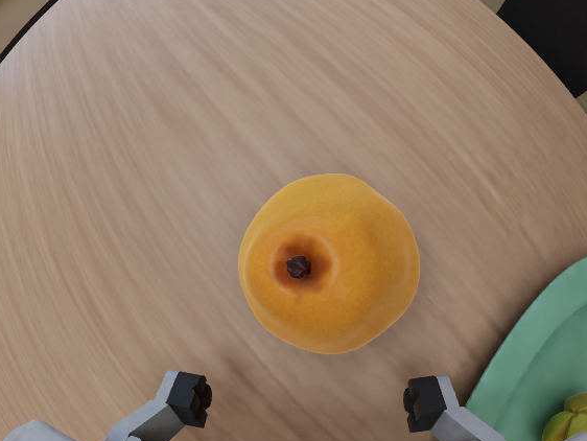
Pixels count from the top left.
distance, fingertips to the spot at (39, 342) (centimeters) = 21.5
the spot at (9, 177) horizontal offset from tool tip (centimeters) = 27.3 left
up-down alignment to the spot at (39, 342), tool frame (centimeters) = 4.5 down
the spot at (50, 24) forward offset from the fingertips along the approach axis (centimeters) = 18.9
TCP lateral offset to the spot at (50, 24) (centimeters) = 31.3 left
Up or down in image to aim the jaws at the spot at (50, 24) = up
